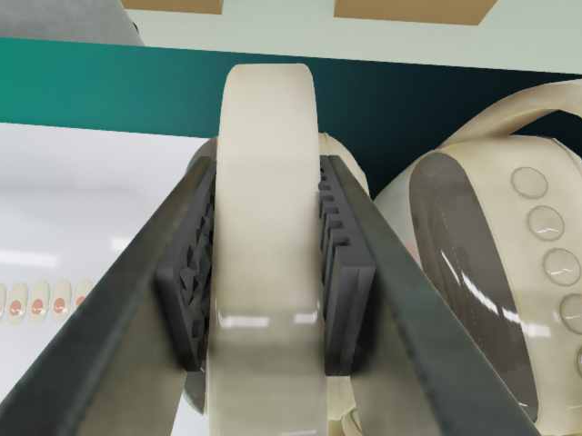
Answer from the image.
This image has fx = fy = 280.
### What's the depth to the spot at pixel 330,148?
10.0 cm

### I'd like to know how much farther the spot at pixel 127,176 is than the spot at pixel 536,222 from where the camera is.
8.3 cm

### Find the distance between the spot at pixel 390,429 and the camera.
3.0 cm

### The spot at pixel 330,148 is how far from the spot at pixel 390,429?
8.4 cm

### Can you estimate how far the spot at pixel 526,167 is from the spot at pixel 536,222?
2.0 cm

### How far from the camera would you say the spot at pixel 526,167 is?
10.1 cm

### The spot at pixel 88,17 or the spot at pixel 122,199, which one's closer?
The spot at pixel 122,199

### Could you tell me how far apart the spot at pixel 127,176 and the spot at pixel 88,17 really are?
21.9 cm

